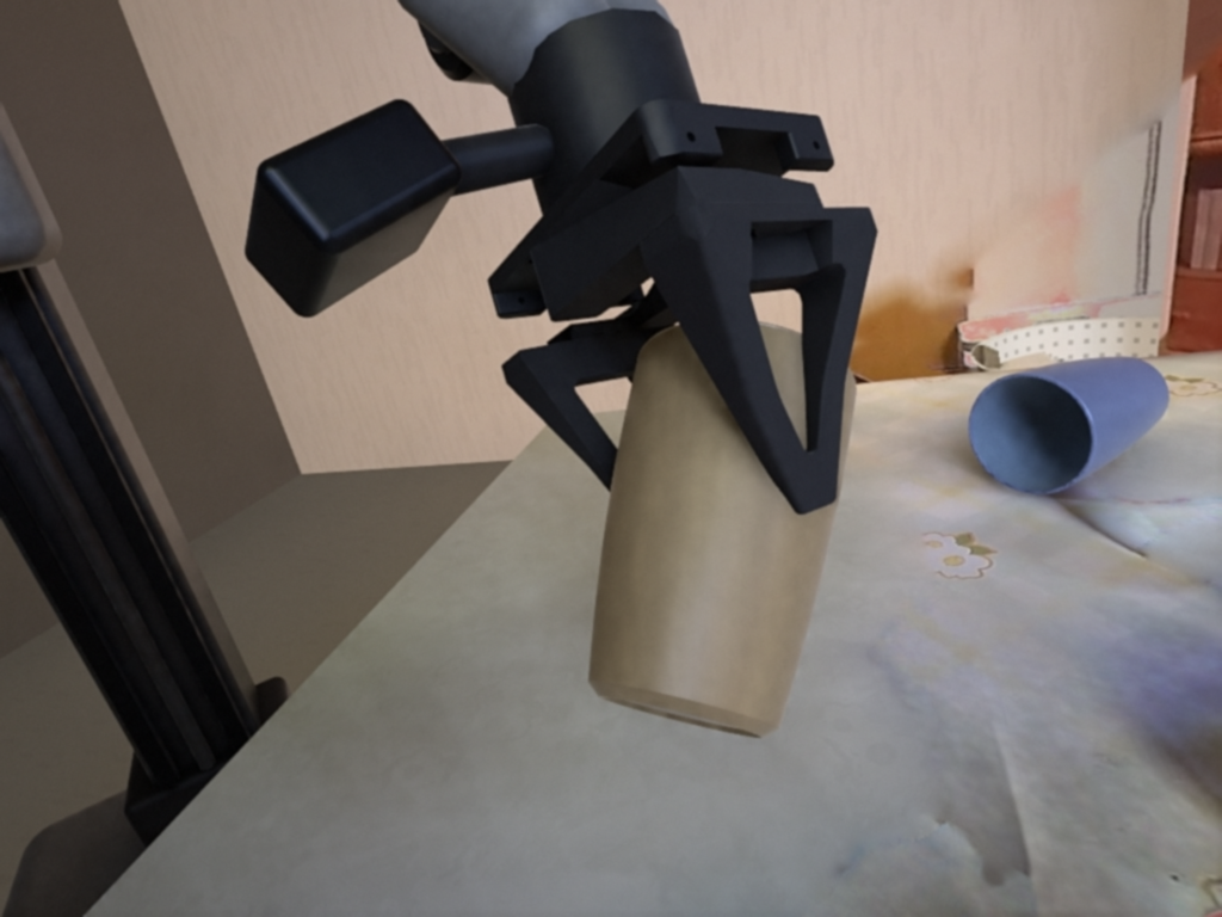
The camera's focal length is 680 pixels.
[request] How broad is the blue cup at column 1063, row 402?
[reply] 68 mm.
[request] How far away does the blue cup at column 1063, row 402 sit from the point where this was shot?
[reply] 449 mm.
